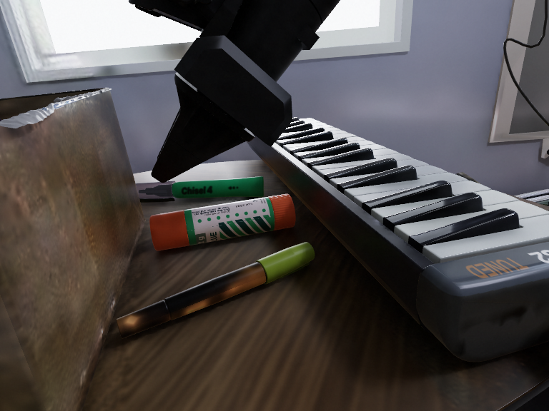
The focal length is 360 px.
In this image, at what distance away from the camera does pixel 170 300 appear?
178mm

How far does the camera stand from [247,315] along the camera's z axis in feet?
0.604

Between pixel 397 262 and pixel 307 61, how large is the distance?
1.885 m

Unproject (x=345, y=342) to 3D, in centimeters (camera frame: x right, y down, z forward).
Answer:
(3.3, 6.3, 16.3)

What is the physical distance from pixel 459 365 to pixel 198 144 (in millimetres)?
191

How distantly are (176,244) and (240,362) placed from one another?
0.110 metres

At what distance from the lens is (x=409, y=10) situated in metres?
1.771

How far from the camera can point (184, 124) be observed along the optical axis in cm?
22.9

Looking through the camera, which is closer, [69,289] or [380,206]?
[69,289]

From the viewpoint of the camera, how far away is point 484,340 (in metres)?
0.141

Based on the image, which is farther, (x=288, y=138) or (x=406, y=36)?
(x=406, y=36)

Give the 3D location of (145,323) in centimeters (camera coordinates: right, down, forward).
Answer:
(-6.2, 5.7, 17.1)

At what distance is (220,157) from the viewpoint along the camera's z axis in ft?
6.787

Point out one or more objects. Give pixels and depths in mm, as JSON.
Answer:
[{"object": "green highlighter", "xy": [196, 188], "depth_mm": 330}, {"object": "glue stick", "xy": [200, 220], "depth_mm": 244}]

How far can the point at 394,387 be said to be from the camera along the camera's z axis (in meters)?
0.139

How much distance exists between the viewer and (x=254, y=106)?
178 mm
